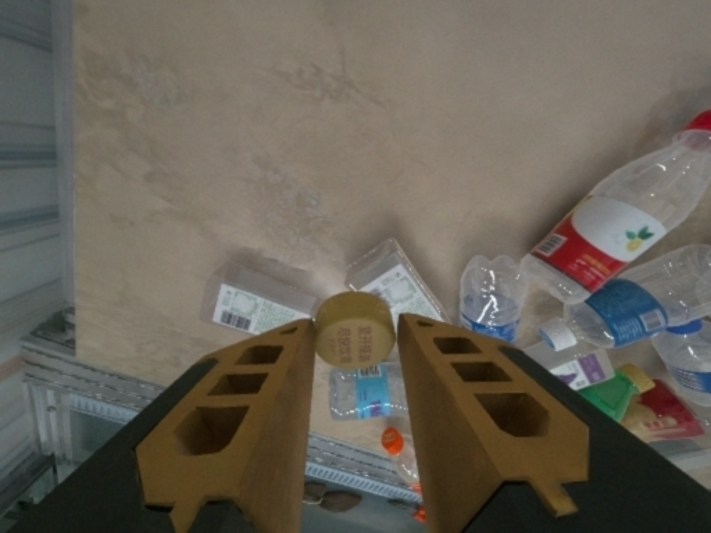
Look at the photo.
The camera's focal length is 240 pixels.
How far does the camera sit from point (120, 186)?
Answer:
approx. 238 millimetres
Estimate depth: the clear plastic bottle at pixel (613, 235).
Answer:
approx. 194 millimetres
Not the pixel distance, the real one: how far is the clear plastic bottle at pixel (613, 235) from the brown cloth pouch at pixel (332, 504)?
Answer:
approx. 625 millimetres
